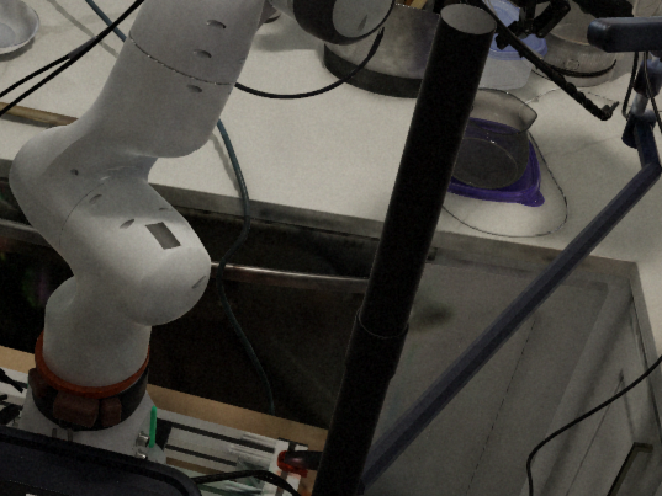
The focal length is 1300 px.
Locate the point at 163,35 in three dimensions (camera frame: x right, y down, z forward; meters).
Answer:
(-0.150, -0.192, 1.162)

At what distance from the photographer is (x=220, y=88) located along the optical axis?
1196mm

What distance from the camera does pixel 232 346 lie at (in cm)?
184.6

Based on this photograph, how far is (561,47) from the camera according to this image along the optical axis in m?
1.94

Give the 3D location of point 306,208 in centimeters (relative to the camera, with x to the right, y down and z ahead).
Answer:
(-3.1, -5.1, 165.1)

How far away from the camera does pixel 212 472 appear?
61.55 inches

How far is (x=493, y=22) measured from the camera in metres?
0.71

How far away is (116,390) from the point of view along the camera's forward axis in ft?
4.51

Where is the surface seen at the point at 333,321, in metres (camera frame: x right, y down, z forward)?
(0.004, 0.101, 1.806)

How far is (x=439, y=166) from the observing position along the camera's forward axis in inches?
29.79

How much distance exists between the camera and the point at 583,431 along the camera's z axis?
186.6cm

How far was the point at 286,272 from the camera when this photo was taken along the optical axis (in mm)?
1692

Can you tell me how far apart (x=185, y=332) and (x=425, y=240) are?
3.519 ft
